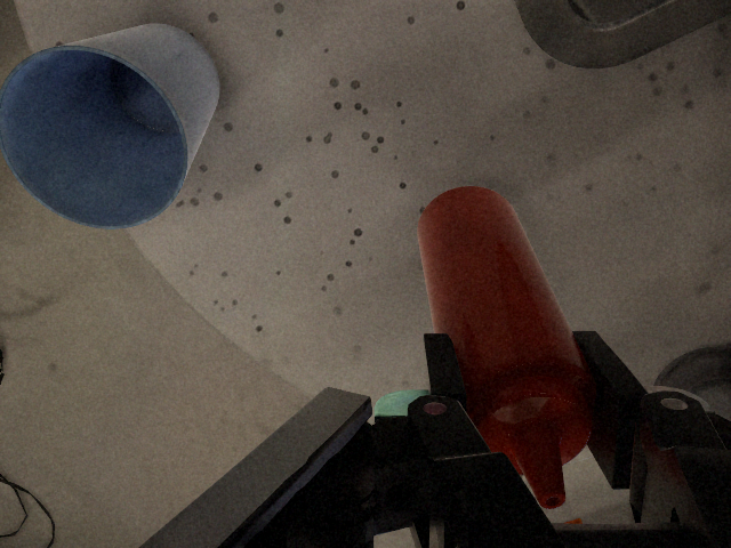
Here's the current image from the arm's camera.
the red squeeze bottle at 519,354 depth from viewpoint (cm): 14
camera proximity the point at 101,401 vs the blue cup at 103,107: blue cup at 103,107
the point at 620,460 depth (from camera) (cm): 13
farther from lens, the point at 78,507 or the point at 338,404: point at 78,507
depth at the point at 632,58 (cm): 22
